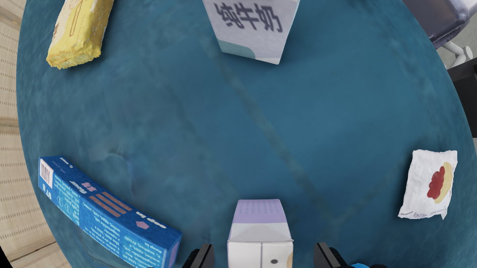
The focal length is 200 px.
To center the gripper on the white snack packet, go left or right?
right
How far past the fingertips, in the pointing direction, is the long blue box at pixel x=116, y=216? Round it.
2 centimeters
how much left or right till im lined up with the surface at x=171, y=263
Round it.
left: 10 centimeters
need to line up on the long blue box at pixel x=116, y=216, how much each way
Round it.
left: 15 centimeters and up: 1 centimeter
